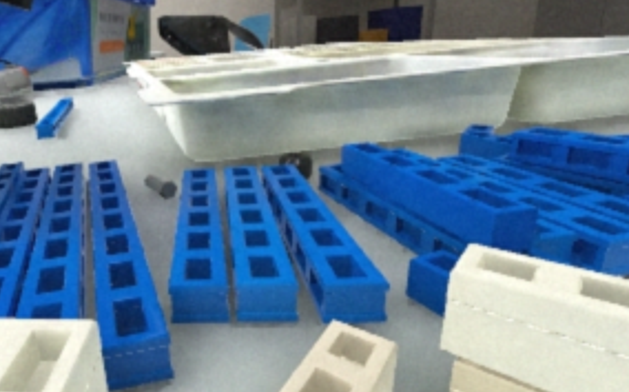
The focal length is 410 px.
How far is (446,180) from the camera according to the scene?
9.8cm

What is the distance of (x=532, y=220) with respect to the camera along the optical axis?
8.4cm

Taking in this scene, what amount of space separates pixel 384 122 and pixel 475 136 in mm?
30

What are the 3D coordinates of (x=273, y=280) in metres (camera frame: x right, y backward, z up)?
(-0.008, -0.069, -0.013)

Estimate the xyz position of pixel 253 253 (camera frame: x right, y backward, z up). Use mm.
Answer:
(-13, -77, -10)

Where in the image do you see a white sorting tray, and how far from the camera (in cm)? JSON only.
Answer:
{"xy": [390, 94], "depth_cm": 17.4}

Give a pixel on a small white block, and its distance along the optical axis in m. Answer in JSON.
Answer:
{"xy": [495, 302], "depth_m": 0.051}

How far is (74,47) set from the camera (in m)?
0.41

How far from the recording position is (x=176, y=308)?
6.6 centimetres

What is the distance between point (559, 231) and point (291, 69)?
0.557ft

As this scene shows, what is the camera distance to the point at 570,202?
0.361 feet

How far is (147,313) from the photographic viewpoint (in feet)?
0.19

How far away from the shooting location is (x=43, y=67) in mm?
412

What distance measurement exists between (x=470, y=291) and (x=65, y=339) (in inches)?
1.61

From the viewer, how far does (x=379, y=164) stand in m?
0.11
